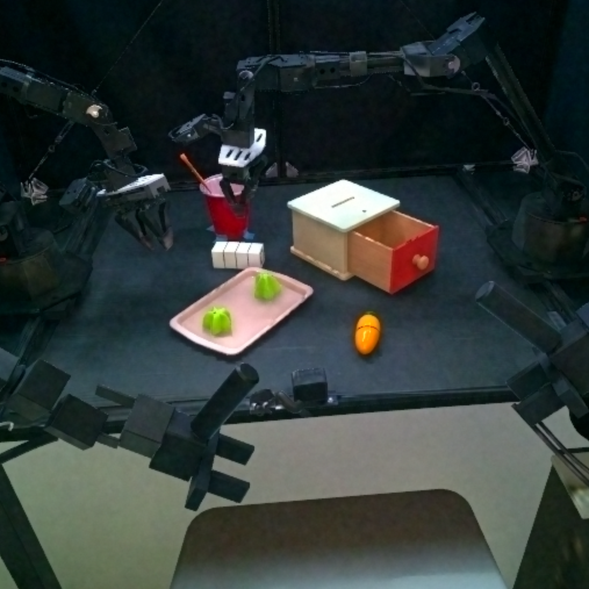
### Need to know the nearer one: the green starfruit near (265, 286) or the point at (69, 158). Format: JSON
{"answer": "green starfruit near (265, 286)"}

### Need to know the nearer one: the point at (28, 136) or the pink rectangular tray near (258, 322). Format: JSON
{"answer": "pink rectangular tray near (258, 322)"}

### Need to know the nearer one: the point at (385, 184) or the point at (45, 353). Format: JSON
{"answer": "point at (45, 353)"}

